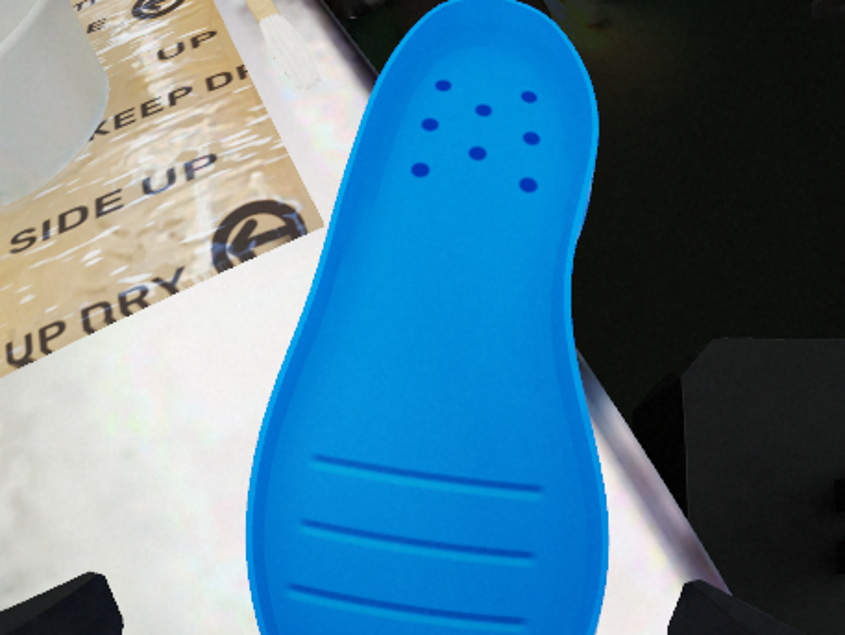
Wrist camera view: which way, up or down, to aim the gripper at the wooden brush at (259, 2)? up
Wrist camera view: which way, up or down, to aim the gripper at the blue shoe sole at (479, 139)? up
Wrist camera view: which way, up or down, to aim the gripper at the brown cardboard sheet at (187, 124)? up
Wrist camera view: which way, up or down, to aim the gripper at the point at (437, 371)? up
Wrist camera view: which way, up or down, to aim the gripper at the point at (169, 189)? up
